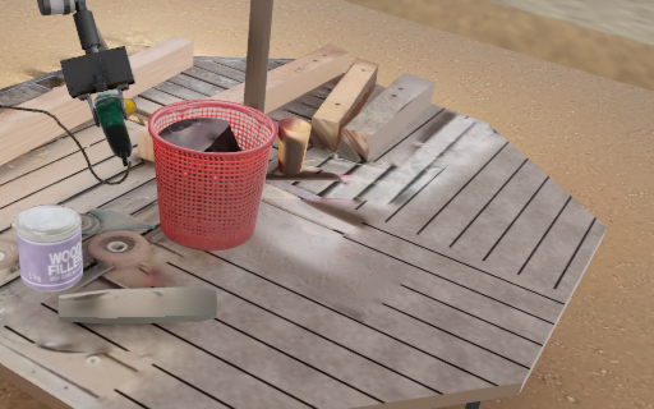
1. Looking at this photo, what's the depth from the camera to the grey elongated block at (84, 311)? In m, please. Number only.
1.30
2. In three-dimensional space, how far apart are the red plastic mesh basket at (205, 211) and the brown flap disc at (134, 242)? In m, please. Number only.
0.16
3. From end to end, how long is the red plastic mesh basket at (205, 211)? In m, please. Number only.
0.32
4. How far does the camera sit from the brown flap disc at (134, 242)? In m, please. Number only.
1.54
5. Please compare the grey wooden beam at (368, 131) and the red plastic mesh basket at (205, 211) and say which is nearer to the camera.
red plastic mesh basket
